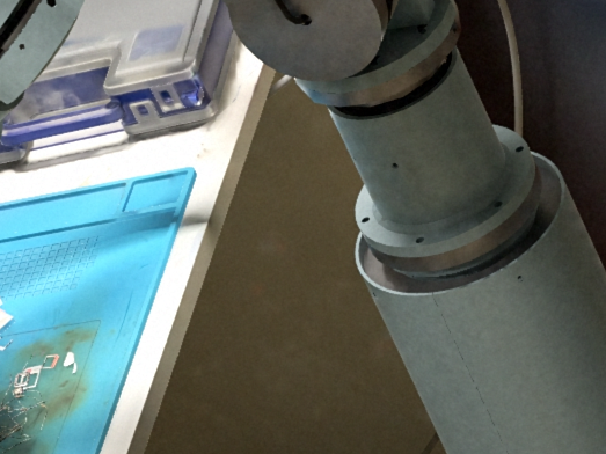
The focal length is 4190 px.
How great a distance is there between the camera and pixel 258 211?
4.051 metres

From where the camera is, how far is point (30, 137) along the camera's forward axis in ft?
11.168

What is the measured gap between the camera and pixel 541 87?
3.949 meters

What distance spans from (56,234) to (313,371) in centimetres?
88.0

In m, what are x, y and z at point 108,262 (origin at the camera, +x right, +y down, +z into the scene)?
(-0.152, 0.028, 3.272)

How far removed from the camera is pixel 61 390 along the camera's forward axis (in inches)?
124.46

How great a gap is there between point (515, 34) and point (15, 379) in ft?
2.910

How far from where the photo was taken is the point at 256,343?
4.167m

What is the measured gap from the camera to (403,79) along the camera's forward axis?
2.886m

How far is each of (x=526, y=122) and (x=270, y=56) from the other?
1135 millimetres

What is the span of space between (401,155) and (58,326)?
41.2 centimetres

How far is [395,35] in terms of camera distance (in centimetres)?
290.2

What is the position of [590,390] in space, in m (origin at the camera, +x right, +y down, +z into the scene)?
(0.208, 0.119, 3.039)

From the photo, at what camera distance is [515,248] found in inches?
117.88

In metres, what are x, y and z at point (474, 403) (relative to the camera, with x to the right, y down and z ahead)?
(0.124, 0.128, 3.033)

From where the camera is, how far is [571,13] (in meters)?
3.884
